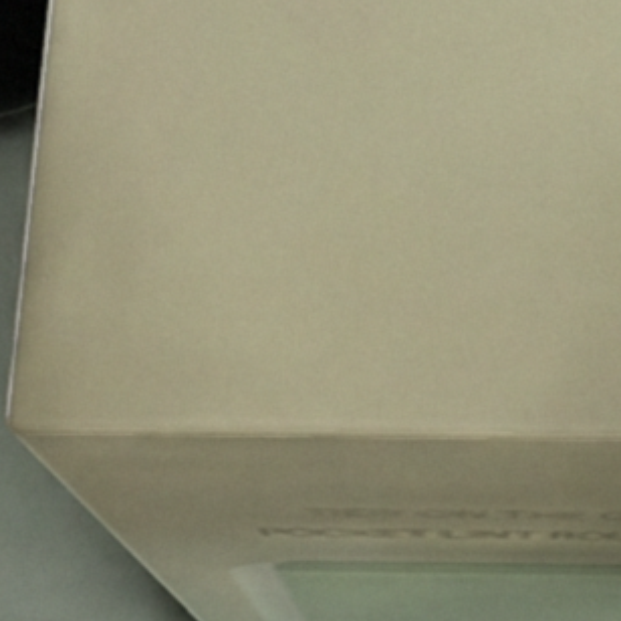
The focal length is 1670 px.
**Would the cream box seen at (323, 194) be more than 1.5 inches from the camera in this shot? (yes/no)**
Yes.

**Would the point at (35, 507) be more than 13 inches from the camera in this shot? (yes/no)**
No.

**Would the point at (101, 23) be more than 7 inches from the camera in this shot? (yes/no)**
No.

**Would the point at (313, 501) be more than 2.7 inches from the camera in this shot? (yes/no)**
Yes.

**Would the point at (3, 341) be more than 3 inches from the camera in this shot? (yes/no)**
Yes.

**Would the point at (71, 107) be more than 5 inches from the camera in this shot? (yes/no)**
No.

**Not the pixel distance, the real one: how far is the point at (3, 341) from the cream box seen at (323, 194) (inches)?**
3.2 inches.

**Please verify whether the lens is less than 2 inches from the point at (607, 575). (yes/no)**
No.

